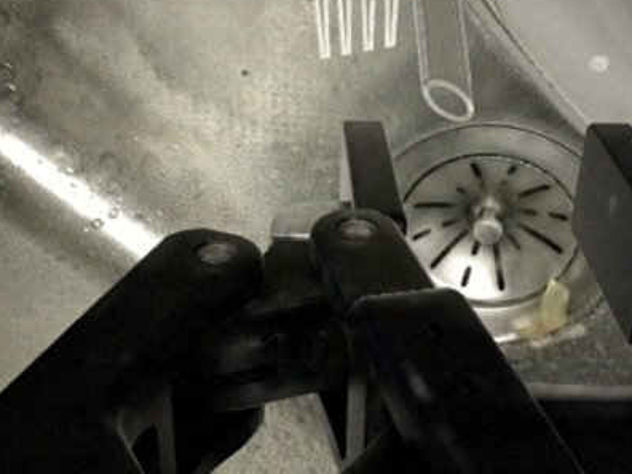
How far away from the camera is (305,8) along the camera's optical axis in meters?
0.391

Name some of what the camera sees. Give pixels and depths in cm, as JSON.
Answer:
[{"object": "clear straw", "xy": [441, 77], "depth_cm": 19.8}, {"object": "fork", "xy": [321, 7], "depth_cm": 23.9}]

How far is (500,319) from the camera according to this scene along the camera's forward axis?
1.537 feet

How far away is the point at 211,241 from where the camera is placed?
0.121 meters

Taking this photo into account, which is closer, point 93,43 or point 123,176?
point 93,43

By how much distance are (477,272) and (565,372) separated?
0.066m

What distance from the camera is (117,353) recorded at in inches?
3.91

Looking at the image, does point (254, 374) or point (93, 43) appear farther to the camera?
point (93, 43)

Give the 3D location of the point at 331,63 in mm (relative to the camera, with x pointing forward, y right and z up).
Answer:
(403, 6, 73)

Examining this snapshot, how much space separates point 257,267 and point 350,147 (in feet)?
0.136

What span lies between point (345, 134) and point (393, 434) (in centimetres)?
7.3

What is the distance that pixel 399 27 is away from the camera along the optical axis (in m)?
0.389

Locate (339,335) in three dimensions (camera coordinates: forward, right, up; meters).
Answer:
(0.124, 0.003, -0.013)

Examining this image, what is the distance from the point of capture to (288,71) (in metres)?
0.408

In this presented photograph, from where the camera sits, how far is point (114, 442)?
87 mm

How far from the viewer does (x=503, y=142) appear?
1.364ft

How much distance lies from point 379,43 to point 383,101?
0.087ft
